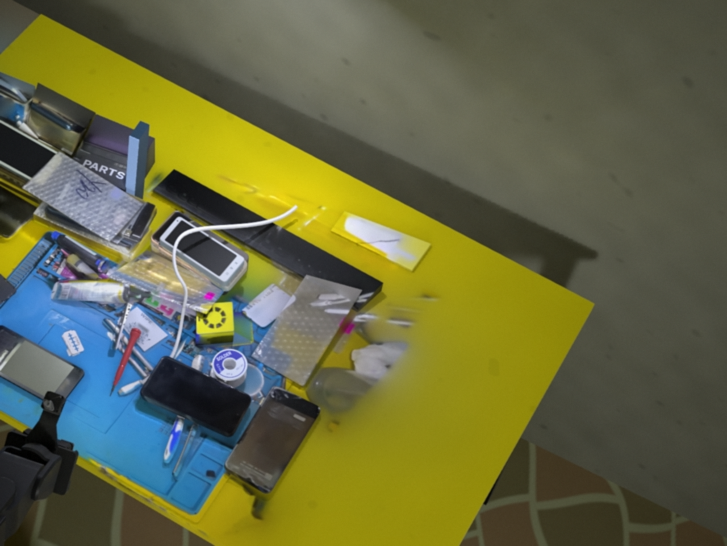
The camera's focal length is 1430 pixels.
**Please report the distance between the lens and the red screwdriver at pixel <135, 335>. [metres] Roughly is fine. Tell me briefly.**
It's roughly 2.2 m from the lens.

**Please report the distance between the lens and the white phone at pixel <190, 249>. [metres] Roughly is fine. Tell me briefly.**
Around 2.3 m.

**closer to camera: the black phone at pixel <189, 386> or the surface at <484, 205>? Tell me briefly.**
The black phone at pixel <189, 386> is closest.

**How far from the camera would you say the long black bar at pixel <298, 259> is? [metres] Roughly is fine. Tell me briefly.**
Approximately 2.4 m.

